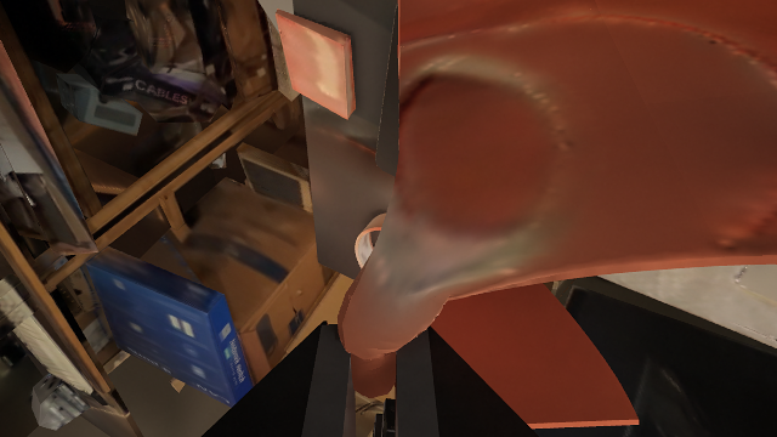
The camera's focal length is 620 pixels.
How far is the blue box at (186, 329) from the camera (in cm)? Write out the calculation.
True size ≈ 39.8 cm
Opposite edges: (91, 278), (245, 360)
Size in the image = √((245 − 91)² + (360 − 278)²) = 174 px
Depth = focal length × true size / size in the image = 620 × 39.8 / 174 = 141.8 cm
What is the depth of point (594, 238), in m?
0.12
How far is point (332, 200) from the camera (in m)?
0.61
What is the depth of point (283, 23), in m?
0.48
